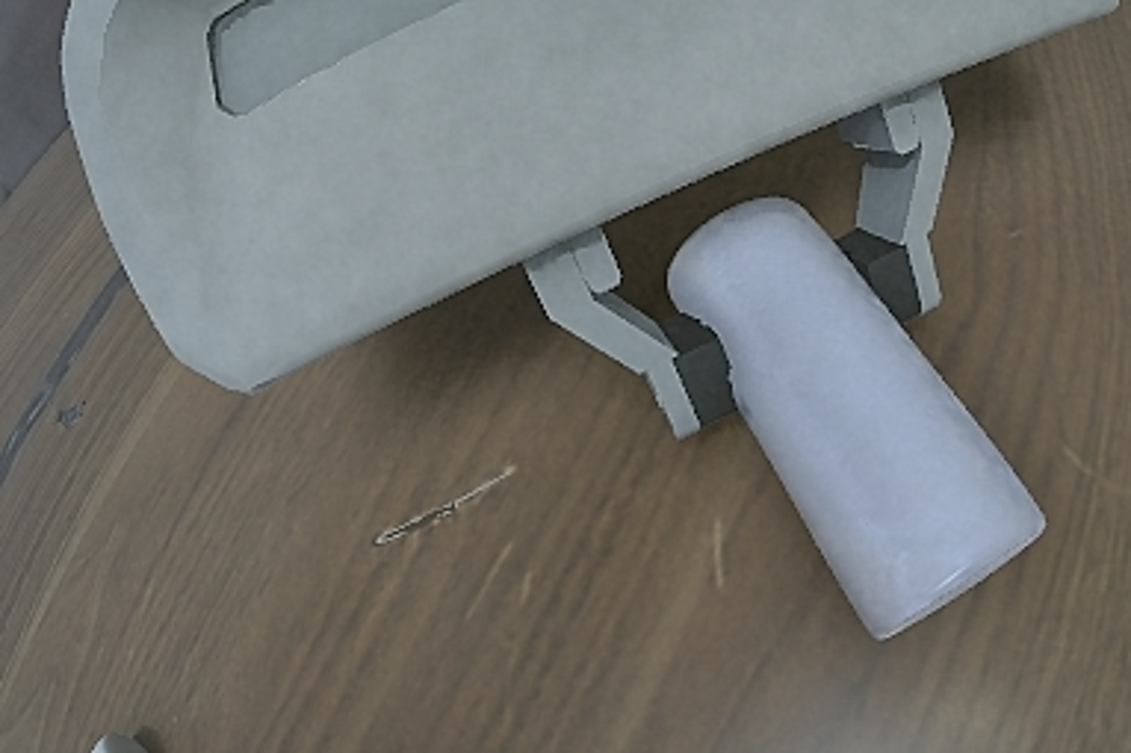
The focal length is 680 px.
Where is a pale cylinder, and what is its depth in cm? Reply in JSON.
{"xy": [778, 276], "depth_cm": 12.3}
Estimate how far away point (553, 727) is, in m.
0.109
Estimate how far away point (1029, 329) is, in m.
0.138
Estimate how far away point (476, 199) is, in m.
0.095
